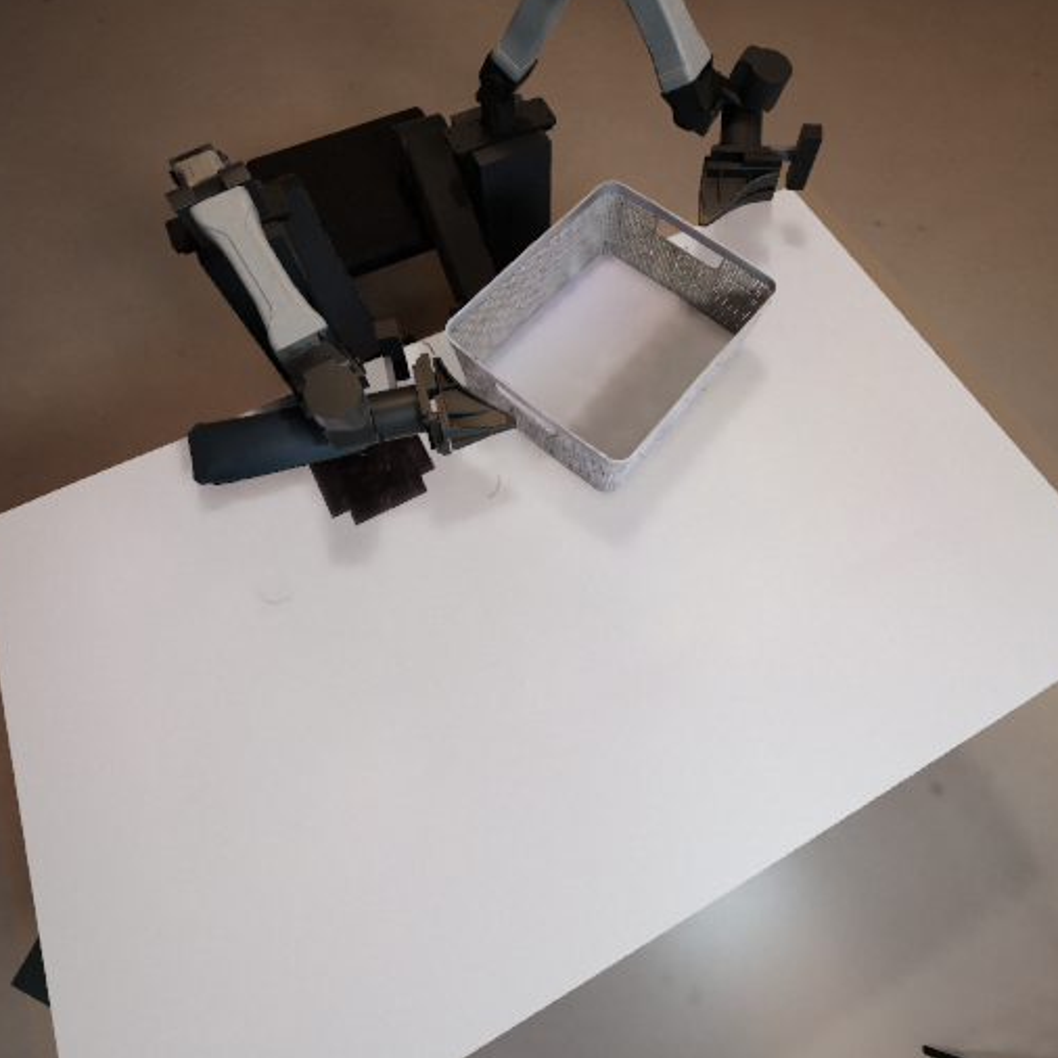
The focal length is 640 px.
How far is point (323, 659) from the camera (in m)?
0.743
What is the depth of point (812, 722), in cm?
71.6
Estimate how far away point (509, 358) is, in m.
0.895
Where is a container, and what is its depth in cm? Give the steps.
Pixel: (632, 369)
Endpoints: (525, 249), (698, 399)
Size in pixels = sqrt((698 - 525)^2 + (399 - 249)^2) = 229 px
Actual size ≈ 29.2 cm
Distance = focal length * actual size / size in pixels = 640 * 29.2 / 229 = 81.6 cm
